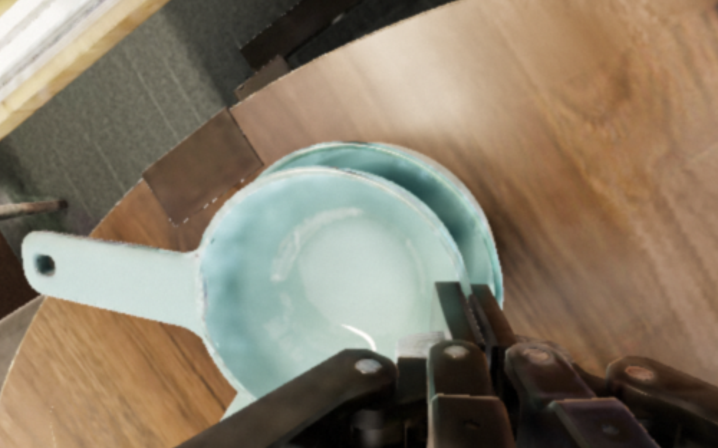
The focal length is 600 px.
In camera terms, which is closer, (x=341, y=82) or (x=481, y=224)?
(x=481, y=224)

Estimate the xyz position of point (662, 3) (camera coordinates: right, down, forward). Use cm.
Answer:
(9.9, -7.2, 19.6)

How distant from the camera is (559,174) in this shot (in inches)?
8.52

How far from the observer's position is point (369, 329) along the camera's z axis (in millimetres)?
201

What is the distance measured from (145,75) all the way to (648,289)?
1445mm

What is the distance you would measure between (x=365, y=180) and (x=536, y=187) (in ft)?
0.297

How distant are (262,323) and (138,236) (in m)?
0.105

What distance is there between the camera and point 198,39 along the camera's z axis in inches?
55.16

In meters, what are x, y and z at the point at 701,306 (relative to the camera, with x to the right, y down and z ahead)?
(0.122, 0.029, 0.213)

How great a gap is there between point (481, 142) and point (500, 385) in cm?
11.6

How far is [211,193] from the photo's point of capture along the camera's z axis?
25.5 cm

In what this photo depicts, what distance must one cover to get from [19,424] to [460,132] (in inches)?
10.98

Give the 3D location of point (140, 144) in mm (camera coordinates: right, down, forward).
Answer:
(-551, -201, 1508)

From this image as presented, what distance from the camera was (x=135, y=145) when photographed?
151.2cm

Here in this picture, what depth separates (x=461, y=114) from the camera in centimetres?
22.1

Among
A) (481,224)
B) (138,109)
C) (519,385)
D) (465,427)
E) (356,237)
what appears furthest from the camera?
(138,109)

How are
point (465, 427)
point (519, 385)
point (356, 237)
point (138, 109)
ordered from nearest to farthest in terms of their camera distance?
point (465, 427) < point (519, 385) < point (356, 237) < point (138, 109)

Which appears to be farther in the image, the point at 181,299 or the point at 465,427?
the point at 181,299

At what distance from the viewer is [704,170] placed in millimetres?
203

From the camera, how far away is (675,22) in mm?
196

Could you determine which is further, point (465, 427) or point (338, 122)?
point (338, 122)

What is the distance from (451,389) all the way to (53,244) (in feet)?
0.495

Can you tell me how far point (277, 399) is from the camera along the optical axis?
103mm
